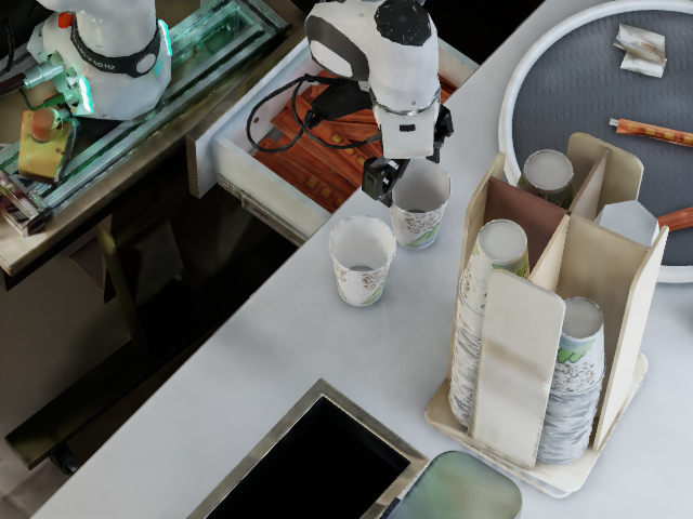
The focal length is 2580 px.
Q: What's the camera depth reading for the paper cup near <360, 252> in centimeters? Round it. Write numbers in words.
A: Three hundred forty-six centimetres
Q: Quick one: depth of the small packets near <631, 63> in centimeters? Round it. Write numbers in words.
A: Three hundred sixty-two centimetres
Q: Is the spot at <389, 76> nearer to the camera than the spot at <340, 174>, or the other way round?
A: The spot at <389, 76>
Q: Any idea how far the pack near <287, 168> is from the red chopstick packet near <652, 133> in centimeters? Round it. Write numbers in words.
A: Fifty-three centimetres
Q: Give an estimate of the distance between the small packets near <631, 63> and the paper cup near <360, 252>. I need it in centimeters. Round it. Write numbers in words.
A: Fifty centimetres
Q: Depth of the spot at <358, 102> from the viewer in centimeters? Round it. Write numbers in words.
A: Three hundred thirty centimetres
Q: How far back from the lens is the pack near <287, 168> in centimeters? Round it. Write numbers in words.
A: Three hundred seventy-two centimetres
Q: Give me the range from the camera to the spot at <403, 464>. I need it in centimeters. Round it. Write numbers in words.
A: Three hundred thirty-seven centimetres
